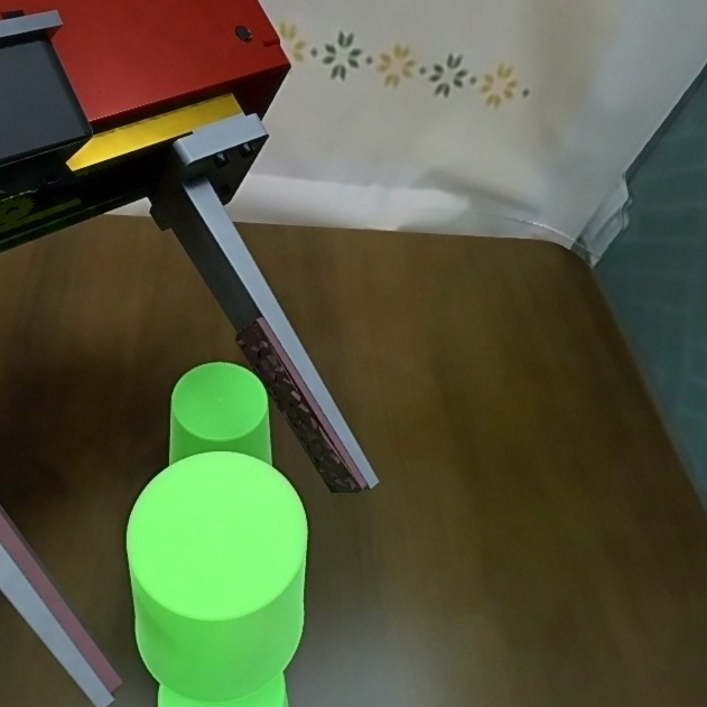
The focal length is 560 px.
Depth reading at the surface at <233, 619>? Approximately 0.12 metres
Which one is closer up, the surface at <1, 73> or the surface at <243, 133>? The surface at <1, 73>
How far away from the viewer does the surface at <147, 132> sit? Approximately 0.14 metres
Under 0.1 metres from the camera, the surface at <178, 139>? No
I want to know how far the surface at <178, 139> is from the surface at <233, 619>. Approximately 0.11 metres
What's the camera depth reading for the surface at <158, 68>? Approximately 0.14 metres
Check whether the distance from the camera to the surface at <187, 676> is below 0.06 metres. No
